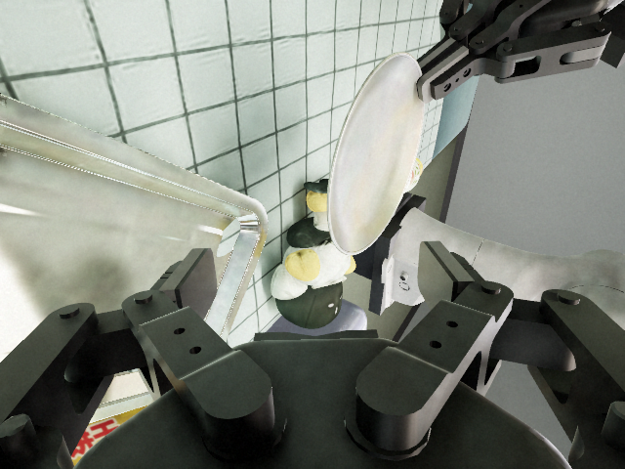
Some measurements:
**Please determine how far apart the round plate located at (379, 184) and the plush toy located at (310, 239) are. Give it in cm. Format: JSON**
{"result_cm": 11.5}

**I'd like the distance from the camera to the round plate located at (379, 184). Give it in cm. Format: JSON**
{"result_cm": 27.8}

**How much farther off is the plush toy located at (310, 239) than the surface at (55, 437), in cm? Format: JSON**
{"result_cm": 29.7}

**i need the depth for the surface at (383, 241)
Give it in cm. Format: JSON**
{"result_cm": 64.8}

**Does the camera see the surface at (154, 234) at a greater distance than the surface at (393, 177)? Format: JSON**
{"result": false}

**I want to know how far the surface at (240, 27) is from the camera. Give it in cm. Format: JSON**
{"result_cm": 25.4}

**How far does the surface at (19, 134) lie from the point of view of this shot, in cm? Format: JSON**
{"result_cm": 16.0}

